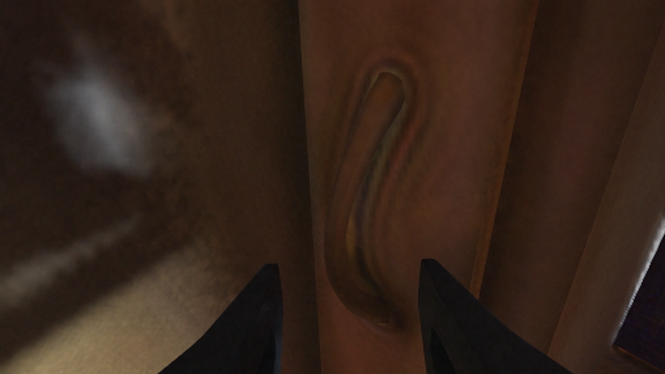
measured distance the spot at pixel (337, 247) to the spot at pixel (388, 361) (inches): 2
camera depth of the spot at pixel (388, 361) (inches): 6
the spot at pixel (337, 247)/the spot at pixel (258, 361) farther from lens: spot at pixel (337, 247)
